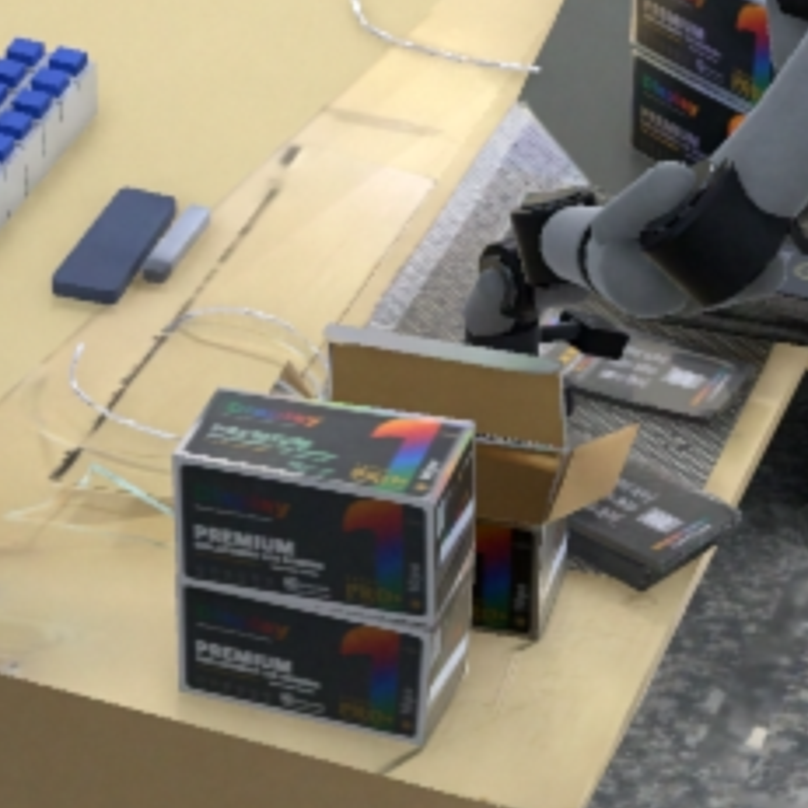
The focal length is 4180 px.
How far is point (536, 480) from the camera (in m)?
3.10
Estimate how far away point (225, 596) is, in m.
2.94
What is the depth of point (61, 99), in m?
3.62
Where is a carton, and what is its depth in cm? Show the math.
Position in the image: (397, 498)
Opposite edges: (171, 484), (475, 526)
Size in the image = √((475 - 171)² + (526 - 484)²) = 307 px
True size ≈ 22.1 cm
Depth = focal length · true size / size in the image = 4180 · 22.1 / 307 = 300.9 cm
